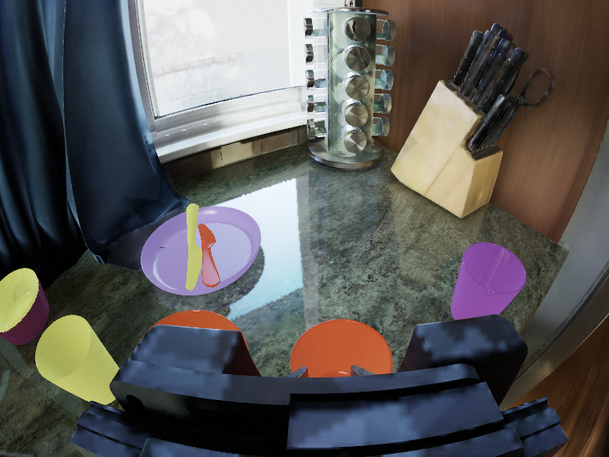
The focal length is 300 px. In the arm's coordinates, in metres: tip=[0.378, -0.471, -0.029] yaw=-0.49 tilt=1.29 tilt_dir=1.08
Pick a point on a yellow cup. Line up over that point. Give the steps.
Yellow cup: pixel (68, 350)
Spot straight below the gripper: (328, 406)
Offset right in the image ~ -0.278 m
Offset up in the image ~ 0.023 m
Image right, in the arm's axes = (cos(yaw), sin(yaw)) = (cos(-0.49), sin(-0.49)) = (0.882, -0.471)
Image up, in the arm's axes = (-sin(yaw), cos(yaw)) = (0.471, 0.882)
Move = offset right * image right + offset up * image up = -0.278 * (0.882, -0.471) + 0.023 * (0.471, 0.882) = (-0.234, 0.151) m
Goal = tip + move = (0.378, -0.471) + (-0.234, 0.151) = (0.144, -0.320) m
Distance to move = sqrt((-0.234)**2 + 0.151**2) = 0.278 m
Lined up to begin with (within 0.02 m)? 0.278 >= 0.02, so no
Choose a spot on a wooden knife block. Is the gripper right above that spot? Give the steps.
Wooden knife block: pixel (453, 159)
Spot straight below the gripper: (328, 406)
Offset right in the image ~ 0.214 m
Offset up in the image ~ 0.349 m
Image right, in the arm's axes = (cos(yaw), sin(yaw)) = (cos(-0.49), sin(-0.49)) = (0.882, -0.471)
Image up, in the arm's axes = (-sin(yaw), cos(yaw)) = (0.471, 0.882)
Move = offset right * image right + offset up * image up = 0.214 * (0.882, -0.471) + 0.349 * (0.471, 0.882) = (0.353, 0.207) m
Goal = tip + move = (0.378, -0.471) + (0.353, 0.207) = (0.731, -0.264) m
Distance to move = sqrt(0.353**2 + 0.207**2) = 0.409 m
Lined up (within 0.02 m)? 0.409 >= 0.02, so no
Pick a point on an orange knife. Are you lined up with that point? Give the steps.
Orange knife: pixel (211, 272)
Spot straight below the gripper: (328, 406)
Offset right in the image ~ -0.141 m
Offset up in the image ~ 0.174 m
Image right, in the arm's axes = (cos(yaw), sin(yaw)) = (cos(-0.49), sin(-0.49)) = (0.882, -0.471)
Image up, in the arm's axes = (-sin(yaw), cos(yaw)) = (0.471, 0.882)
Move = offset right * image right + offset up * image up = -0.141 * (0.882, -0.471) + 0.174 * (0.471, 0.882) = (-0.042, 0.220) m
Goal = tip + move = (0.378, -0.471) + (-0.042, 0.220) = (0.336, -0.251) m
Distance to move = sqrt((-0.042)**2 + 0.220**2) = 0.224 m
Lined up (within 0.02 m)? 0.224 >= 0.02, so no
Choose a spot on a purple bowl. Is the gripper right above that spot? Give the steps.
Purple bowl: pixel (24, 331)
Spot straight below the gripper: (328, 406)
Offset right in the image ~ -0.404 m
Offset up in the image ~ 0.034 m
Image right, in the arm's axes = (cos(yaw), sin(yaw)) = (cos(-0.49), sin(-0.49)) = (0.882, -0.471)
Image up, in the arm's axes = (-sin(yaw), cos(yaw)) = (0.471, 0.882)
Move = offset right * image right + offset up * image up = -0.404 * (0.882, -0.471) + 0.034 * (0.471, 0.882) = (-0.340, 0.220) m
Goal = tip + move = (0.378, -0.471) + (-0.340, 0.220) = (0.038, -0.251) m
Distance to move = sqrt((-0.340)**2 + 0.220**2) = 0.405 m
Lined up (within 0.02 m)? 0.405 >= 0.02, so no
